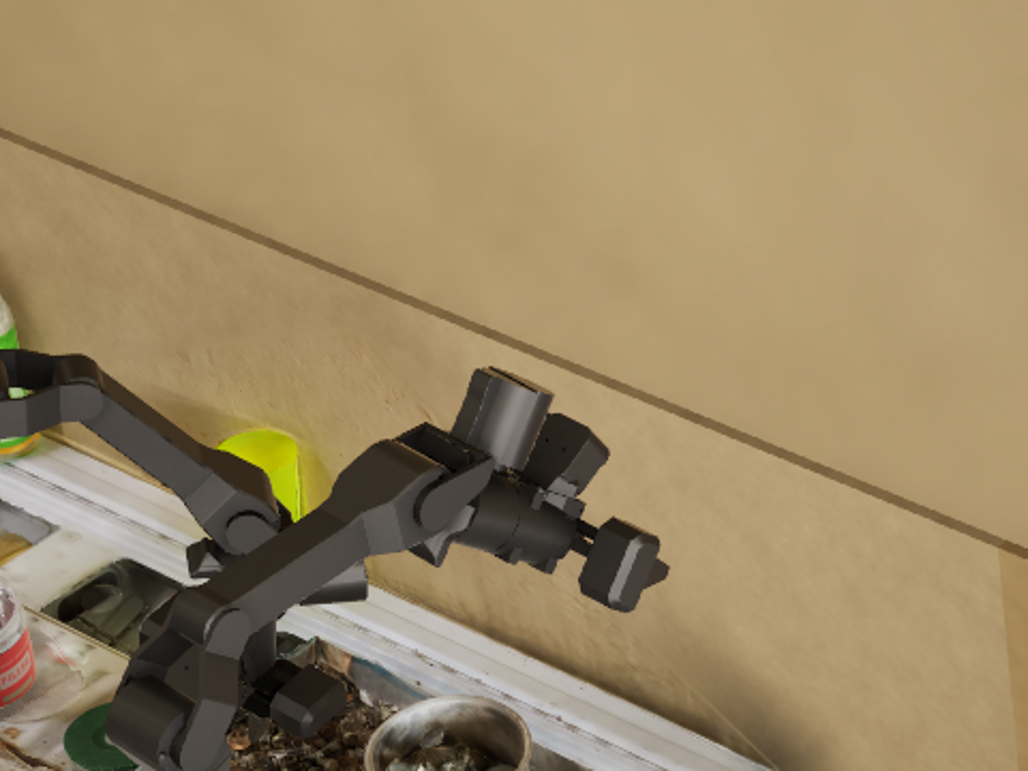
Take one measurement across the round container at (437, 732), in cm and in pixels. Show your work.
Real span ≈ 13.2 cm
Endpoints: (372, 732), (530, 732)
Apparent span = 530 - 372 = 158 px
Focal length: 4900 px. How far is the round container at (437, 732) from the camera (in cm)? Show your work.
Depth = focal length · real span / apparent span = 4900 · 13.2 / 158 = 409.4 cm
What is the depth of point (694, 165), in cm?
383.1
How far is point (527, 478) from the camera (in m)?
3.648
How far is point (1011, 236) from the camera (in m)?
3.602
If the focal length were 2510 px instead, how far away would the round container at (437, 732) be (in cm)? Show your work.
Depth = focal length · real span / apparent span = 2510 · 13.2 / 158 = 209.7 cm
